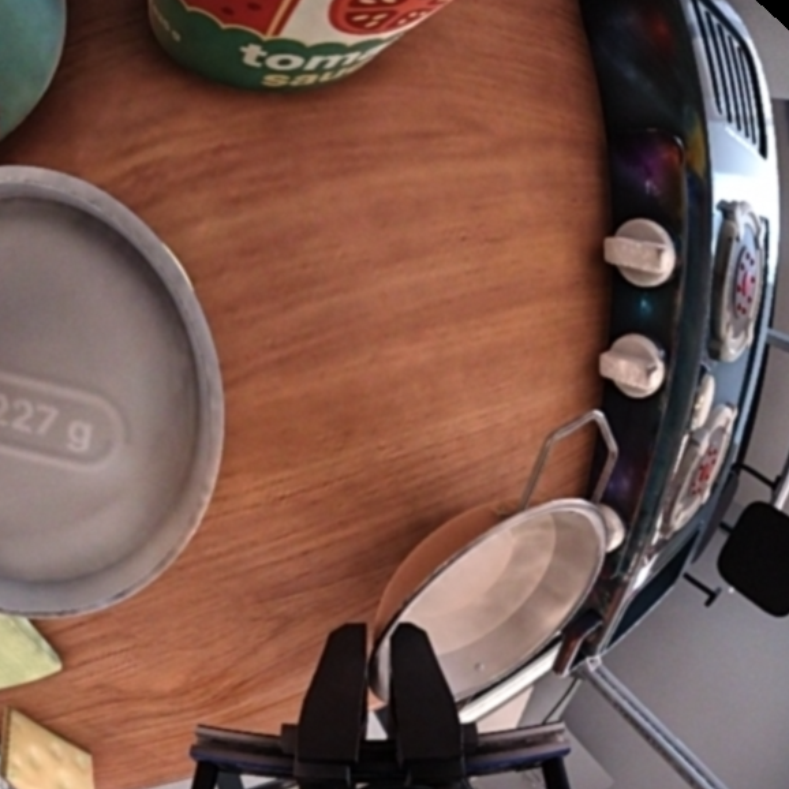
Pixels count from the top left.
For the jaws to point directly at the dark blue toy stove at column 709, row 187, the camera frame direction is up.
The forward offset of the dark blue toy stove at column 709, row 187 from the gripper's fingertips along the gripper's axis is 1.8 inches.
